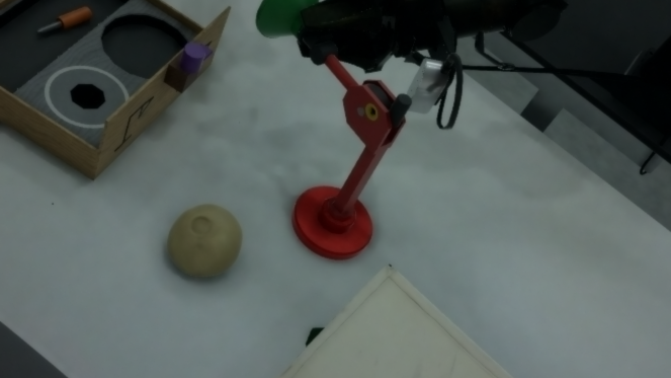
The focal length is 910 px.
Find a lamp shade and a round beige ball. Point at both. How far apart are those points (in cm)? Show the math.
Lamp shade: pixel (279, 3), depth: about 85.4 cm
Round beige ball: pixel (195, 236), depth: about 83.2 cm
Difference in the image plane: about 23.1 cm
Depth difference = 85.4 - 83.2 = 2.2 cm
Total distance = sqrt(difference in the image plane^2 + depth difference^2) = sqrt(23.1^2 + 2.2^2) = 23.2 cm
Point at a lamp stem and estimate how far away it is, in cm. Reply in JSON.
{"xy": [365, 103], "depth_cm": 83.5}
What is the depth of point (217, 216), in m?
0.848
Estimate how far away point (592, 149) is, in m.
2.429
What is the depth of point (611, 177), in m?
2.391
